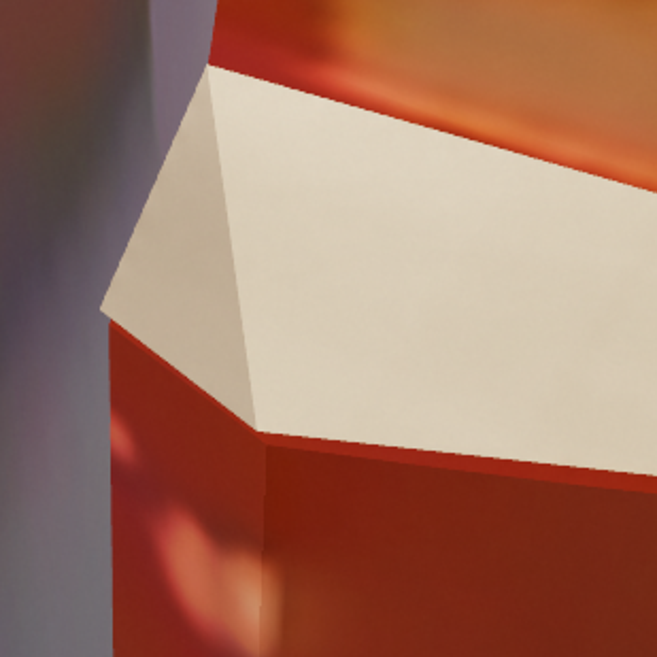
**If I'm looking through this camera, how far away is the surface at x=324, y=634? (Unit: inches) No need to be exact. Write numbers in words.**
thirteen inches

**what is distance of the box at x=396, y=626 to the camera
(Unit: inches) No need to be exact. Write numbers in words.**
thirteen inches

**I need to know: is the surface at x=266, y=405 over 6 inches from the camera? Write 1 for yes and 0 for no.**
1

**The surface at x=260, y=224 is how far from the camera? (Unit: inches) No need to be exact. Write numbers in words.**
thirteen inches

